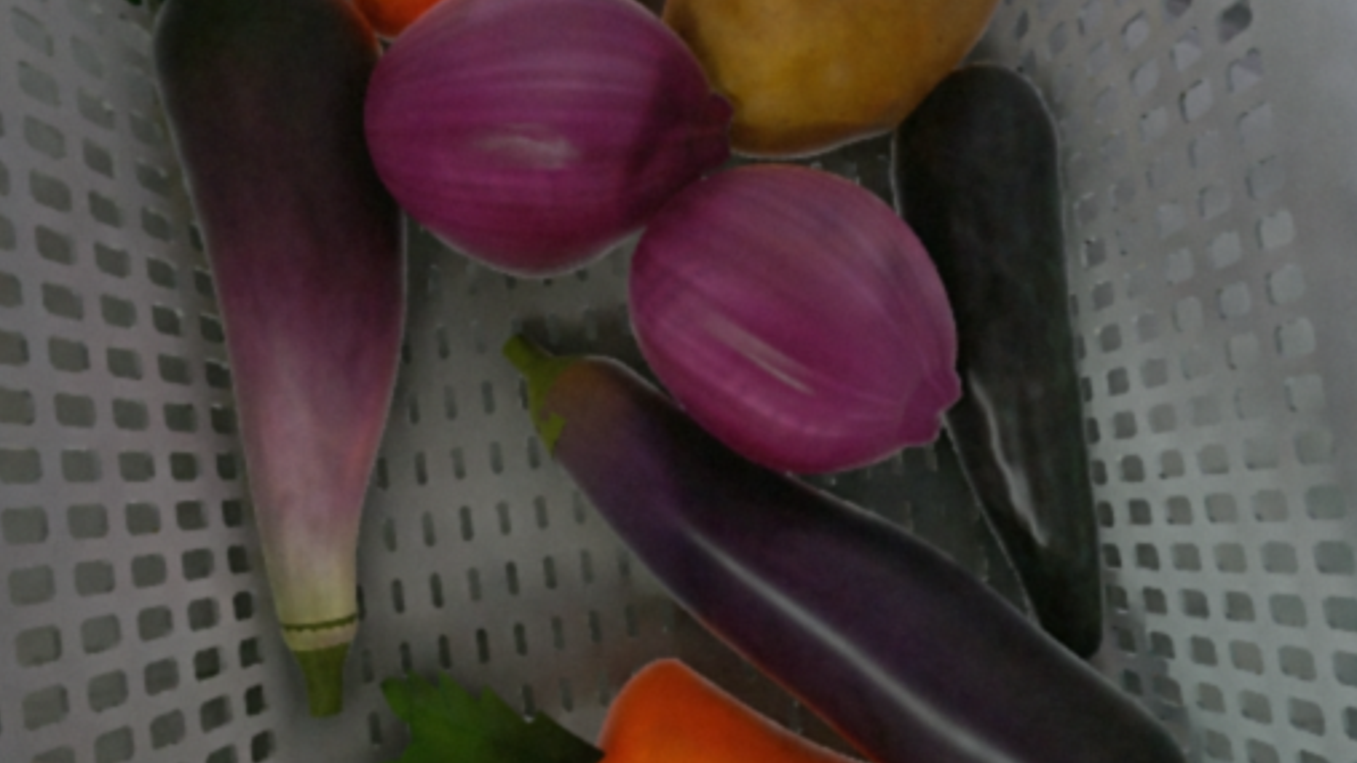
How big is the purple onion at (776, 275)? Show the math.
True size ≈ 6.8 cm
Opposite edges: (740, 166), (842, 470)
Size in the image = sqrt((842 - 740)^2 + (470 - 166)^2) = 321 px
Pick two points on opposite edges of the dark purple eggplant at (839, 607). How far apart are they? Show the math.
True size ≈ 4.5 cm
Opposite edges: (778, 685), (902, 527)
Size in the image = sqrt((902 - 778)^2 + (685 - 527)^2) = 201 px
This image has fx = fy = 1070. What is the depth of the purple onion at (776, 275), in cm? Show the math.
Distance from the camera = focal length * true size / size in the image = 1070 * 6.8 / 321 = 22.7 cm
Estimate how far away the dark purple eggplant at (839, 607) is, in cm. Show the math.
Distance from the camera = focal length * true size / size in the image = 1070 * 4.5 / 201 = 24.0 cm
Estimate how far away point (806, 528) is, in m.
0.231
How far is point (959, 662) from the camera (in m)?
0.225
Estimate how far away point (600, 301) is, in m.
0.270
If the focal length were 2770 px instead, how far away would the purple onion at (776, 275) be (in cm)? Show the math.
Distance from the camera = focal length * true size / size in the image = 2770 * 6.8 / 321 = 58.7 cm
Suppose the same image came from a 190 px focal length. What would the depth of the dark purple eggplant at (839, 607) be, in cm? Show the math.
Distance from the camera = focal length * true size / size in the image = 190 * 4.5 / 201 = 4.3 cm
